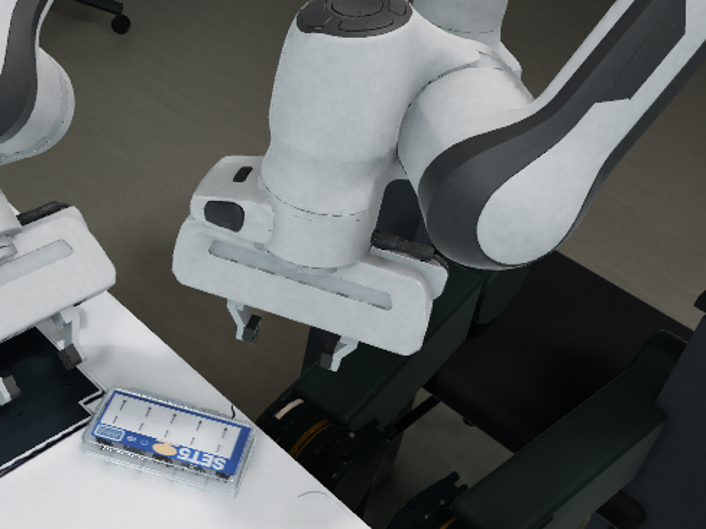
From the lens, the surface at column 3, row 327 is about 740 millimetres away.
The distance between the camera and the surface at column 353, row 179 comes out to 627 millimetres.
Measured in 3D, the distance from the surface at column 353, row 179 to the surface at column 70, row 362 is 312 millimetres.
